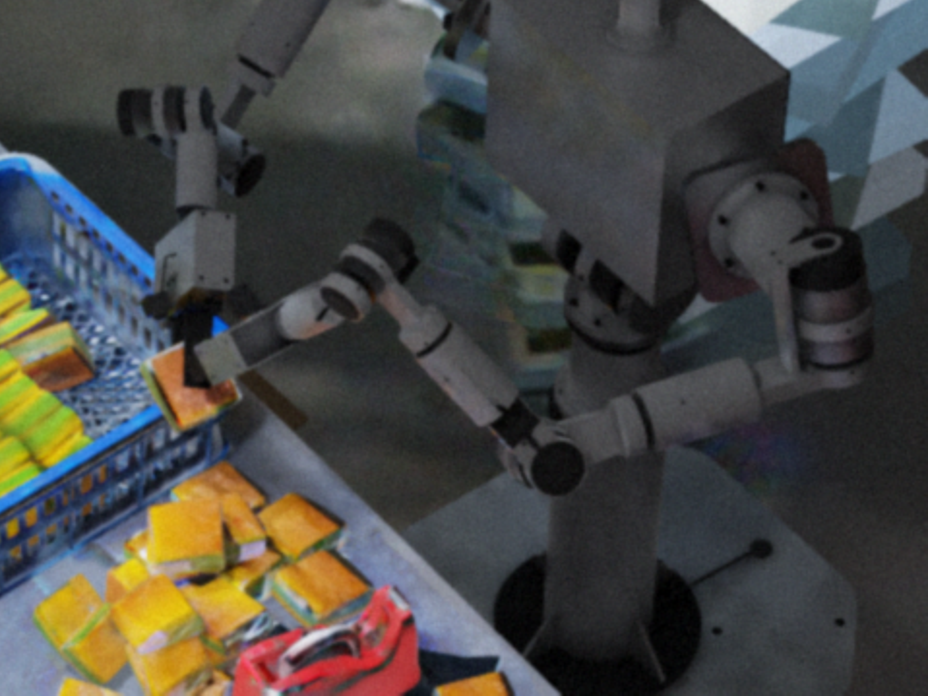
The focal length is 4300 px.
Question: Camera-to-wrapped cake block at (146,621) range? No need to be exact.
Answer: about 4.4 m

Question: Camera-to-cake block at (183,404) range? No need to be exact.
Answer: about 4.4 m

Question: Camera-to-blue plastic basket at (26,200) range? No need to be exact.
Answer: about 4.9 m

